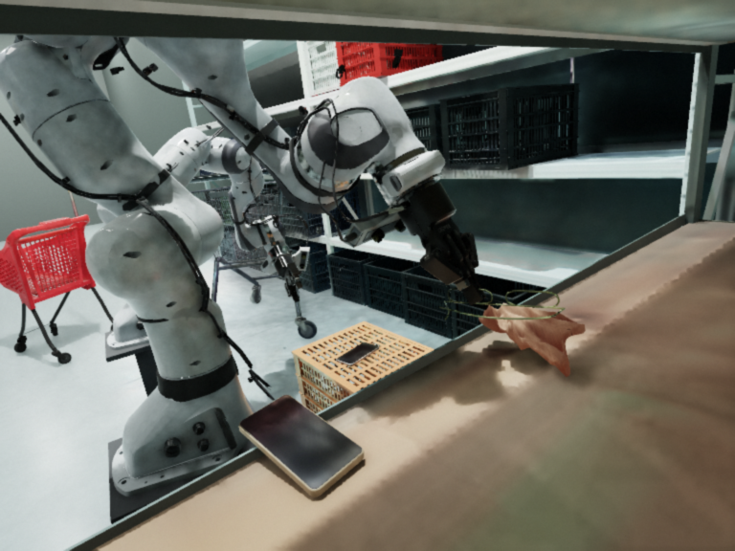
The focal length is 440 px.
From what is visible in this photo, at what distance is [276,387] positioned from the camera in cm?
187.6

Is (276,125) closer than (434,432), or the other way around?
(434,432)

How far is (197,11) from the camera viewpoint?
0.386m

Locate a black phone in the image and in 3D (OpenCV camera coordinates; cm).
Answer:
(362, 354), at (-1.7, 26.1, 146.2)

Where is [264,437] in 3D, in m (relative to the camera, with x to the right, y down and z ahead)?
(-0.118, 0.185, 0.506)

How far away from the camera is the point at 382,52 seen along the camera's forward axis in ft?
6.611

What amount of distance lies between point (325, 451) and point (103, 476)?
4.471 feet

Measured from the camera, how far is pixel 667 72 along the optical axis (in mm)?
1641

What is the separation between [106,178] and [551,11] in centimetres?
61.3

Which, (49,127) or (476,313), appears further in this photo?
(476,313)

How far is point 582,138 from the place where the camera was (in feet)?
6.353

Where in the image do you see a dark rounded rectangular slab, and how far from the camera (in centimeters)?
[286, 430], 51.4 centimeters

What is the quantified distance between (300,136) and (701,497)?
583 millimetres

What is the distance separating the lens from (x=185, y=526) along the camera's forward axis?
0.429 m

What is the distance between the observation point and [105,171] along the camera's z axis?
22.62 inches

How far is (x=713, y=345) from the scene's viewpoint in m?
0.631

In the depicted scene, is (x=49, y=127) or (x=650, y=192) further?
(x=650, y=192)

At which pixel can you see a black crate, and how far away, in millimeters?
(558,146), 1755 millimeters

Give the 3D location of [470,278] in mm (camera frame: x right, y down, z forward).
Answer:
(146, 5, 627)

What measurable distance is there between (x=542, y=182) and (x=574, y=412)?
71.27 inches
